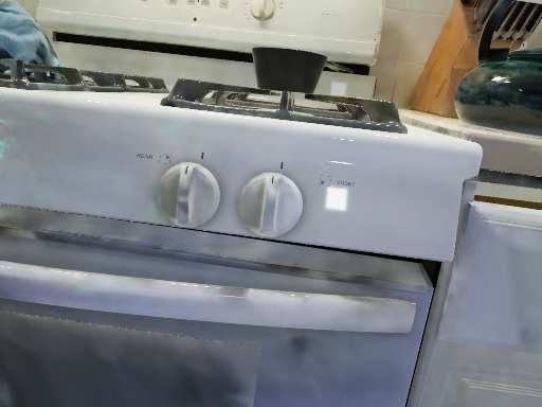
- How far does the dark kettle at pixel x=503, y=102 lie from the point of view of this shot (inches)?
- roughly 17.4 in
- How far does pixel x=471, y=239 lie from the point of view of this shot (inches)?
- roughly 13.7 in
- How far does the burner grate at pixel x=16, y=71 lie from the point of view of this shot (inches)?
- roughly 16.0 in
